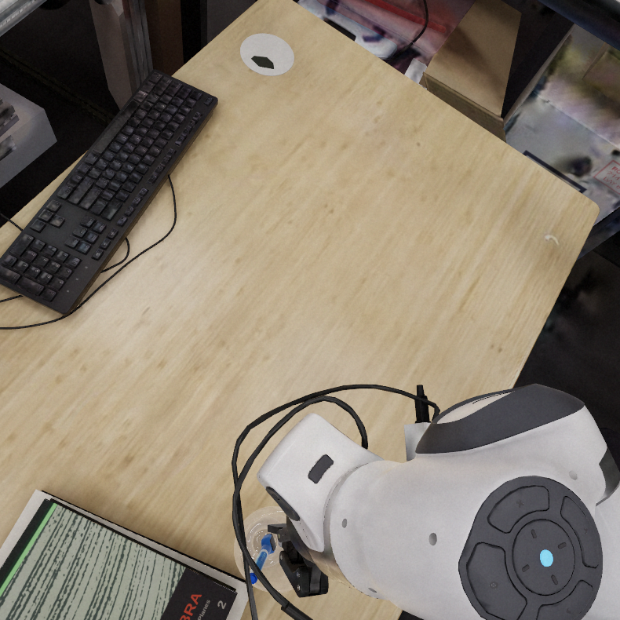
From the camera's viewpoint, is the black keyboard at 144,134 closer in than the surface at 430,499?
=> No.
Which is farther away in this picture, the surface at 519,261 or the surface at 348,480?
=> surface at 519,261
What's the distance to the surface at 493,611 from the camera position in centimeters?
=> 21.2
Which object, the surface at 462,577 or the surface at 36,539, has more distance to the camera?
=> surface at 36,539
